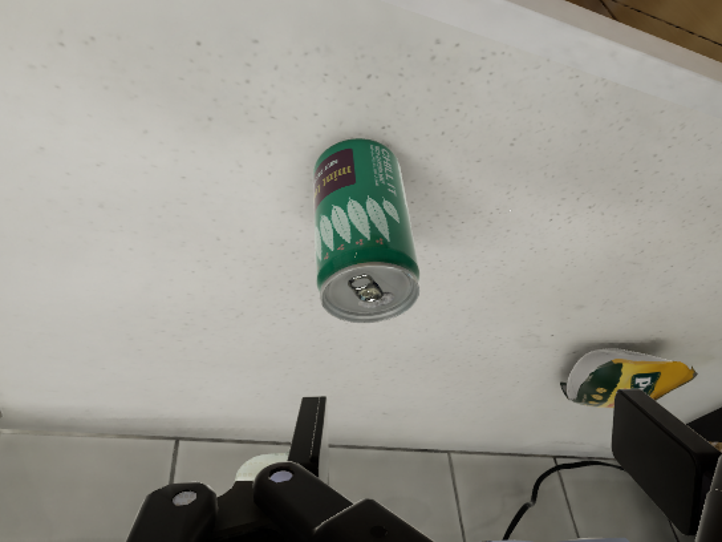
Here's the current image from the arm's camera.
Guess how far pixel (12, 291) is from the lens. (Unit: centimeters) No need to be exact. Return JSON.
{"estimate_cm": 42}

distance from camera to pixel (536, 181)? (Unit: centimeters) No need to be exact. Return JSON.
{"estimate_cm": 37}

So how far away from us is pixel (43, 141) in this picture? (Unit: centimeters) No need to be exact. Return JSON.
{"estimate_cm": 31}

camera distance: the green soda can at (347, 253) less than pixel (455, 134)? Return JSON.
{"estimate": true}

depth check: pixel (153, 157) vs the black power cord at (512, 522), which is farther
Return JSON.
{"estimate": "black power cord at (512, 522)"}

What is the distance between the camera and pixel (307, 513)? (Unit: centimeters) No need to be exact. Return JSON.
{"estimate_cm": 10}

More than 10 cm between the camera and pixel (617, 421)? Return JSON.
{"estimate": true}

